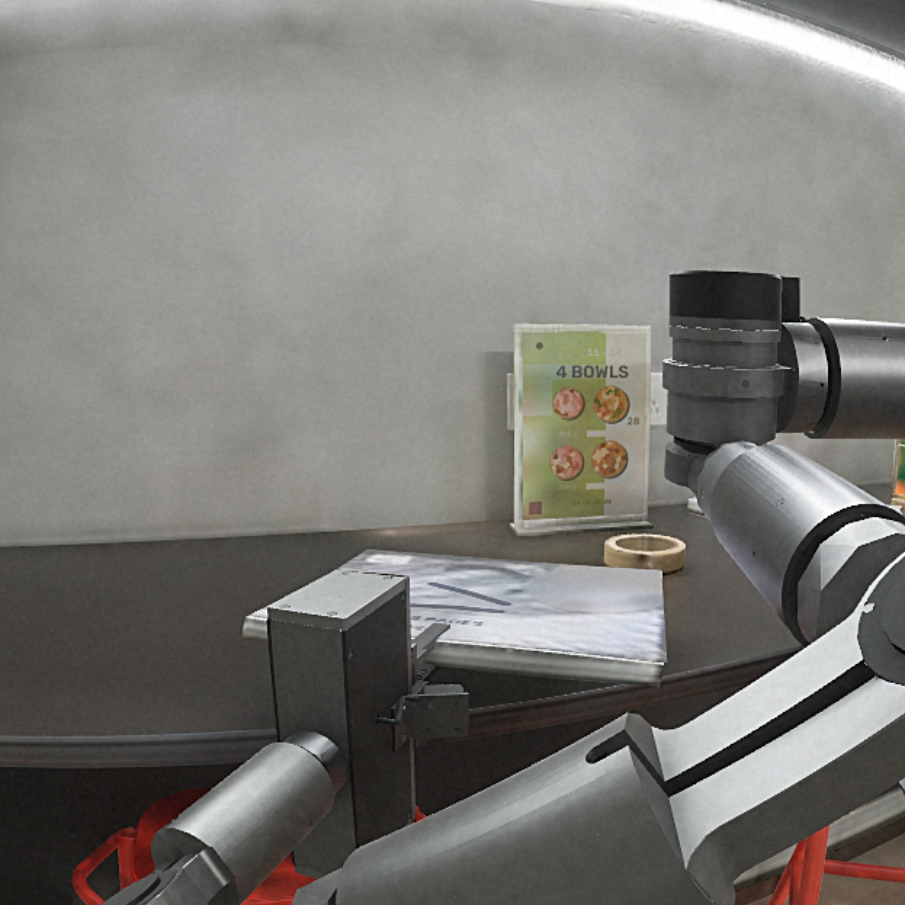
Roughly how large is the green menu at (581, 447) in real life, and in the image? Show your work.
Physical span ≈ 31.1 cm
Edges: (581, 323), (581, 532)
Apparent span = 532 − 323 = 209 px
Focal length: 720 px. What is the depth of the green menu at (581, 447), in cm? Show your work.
Depth = focal length × physical span / apparent span = 720 × 31.1 / 209 = 107.1 cm
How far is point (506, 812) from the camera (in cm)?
15.8
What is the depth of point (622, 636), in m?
0.48
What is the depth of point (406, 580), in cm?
38.1
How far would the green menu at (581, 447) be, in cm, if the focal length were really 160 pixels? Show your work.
Depth = focal length × physical span / apparent span = 160 × 31.1 / 209 = 23.8 cm
